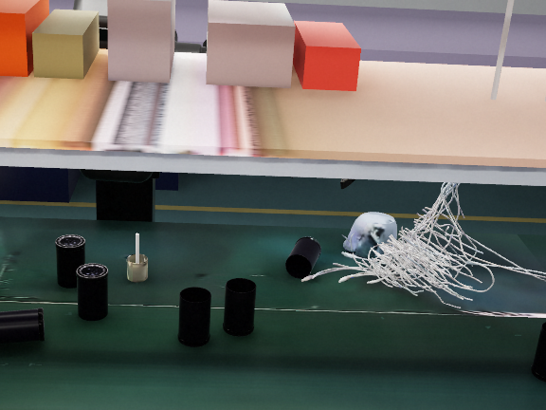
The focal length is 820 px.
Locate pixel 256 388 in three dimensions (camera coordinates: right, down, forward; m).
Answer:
(-0.030, 0.329, 1.476)

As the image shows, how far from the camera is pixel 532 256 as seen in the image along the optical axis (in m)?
2.061

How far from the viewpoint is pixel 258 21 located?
1.344 metres

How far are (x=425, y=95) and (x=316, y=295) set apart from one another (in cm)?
59.1

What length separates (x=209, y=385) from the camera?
1.473m

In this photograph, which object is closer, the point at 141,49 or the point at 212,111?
the point at 212,111

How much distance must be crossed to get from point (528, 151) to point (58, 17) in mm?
816

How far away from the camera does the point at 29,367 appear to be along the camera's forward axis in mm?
1481

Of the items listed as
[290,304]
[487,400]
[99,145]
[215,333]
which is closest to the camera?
[99,145]

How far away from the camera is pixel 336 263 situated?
6.292 feet

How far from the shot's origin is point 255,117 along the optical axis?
120.7 centimetres

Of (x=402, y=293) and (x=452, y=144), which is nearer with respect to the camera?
(x=452, y=144)

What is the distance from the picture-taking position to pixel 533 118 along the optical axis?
1.296m

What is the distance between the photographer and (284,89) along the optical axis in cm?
135.6

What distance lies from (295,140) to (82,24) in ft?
1.613

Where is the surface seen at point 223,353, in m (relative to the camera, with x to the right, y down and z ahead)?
(-0.095, 0.284, 1.570)

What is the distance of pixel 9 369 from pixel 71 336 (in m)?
0.148
